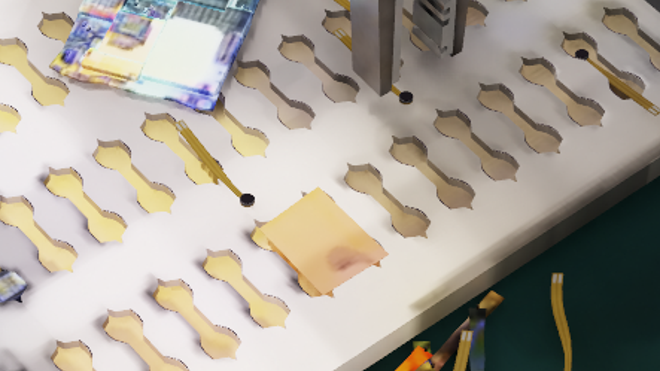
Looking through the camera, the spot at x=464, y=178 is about 625 mm away.
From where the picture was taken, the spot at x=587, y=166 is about 628 mm away.
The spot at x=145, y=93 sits 638 mm from the camera.
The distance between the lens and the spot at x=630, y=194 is 634 mm.
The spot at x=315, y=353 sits 588 mm from the camera.
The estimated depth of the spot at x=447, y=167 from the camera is 627 mm.
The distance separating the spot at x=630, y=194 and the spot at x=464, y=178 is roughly 45 mm.
